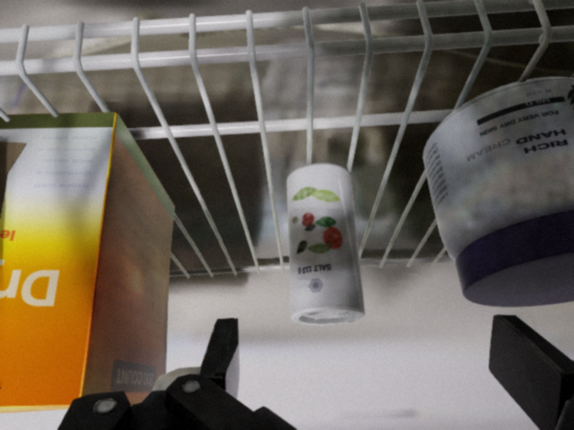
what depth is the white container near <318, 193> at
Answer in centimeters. 26.4 cm or so.
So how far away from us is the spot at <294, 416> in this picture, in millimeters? It's about 428 mm away.
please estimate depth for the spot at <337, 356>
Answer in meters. The spot at <337, 356> sits about 0.450 m away.
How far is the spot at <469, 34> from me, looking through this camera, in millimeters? Depth: 197 mm.
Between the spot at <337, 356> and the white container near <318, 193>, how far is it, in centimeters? Approximately 24.2 cm.
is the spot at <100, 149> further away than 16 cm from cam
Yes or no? Yes.
